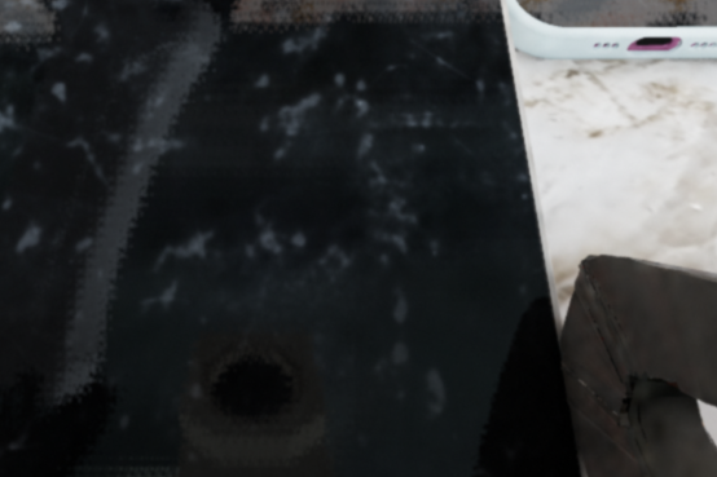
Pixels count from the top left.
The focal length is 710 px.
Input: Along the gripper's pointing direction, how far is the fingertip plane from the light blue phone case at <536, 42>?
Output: About 12.1cm.
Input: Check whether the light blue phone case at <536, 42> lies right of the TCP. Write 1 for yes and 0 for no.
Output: 1
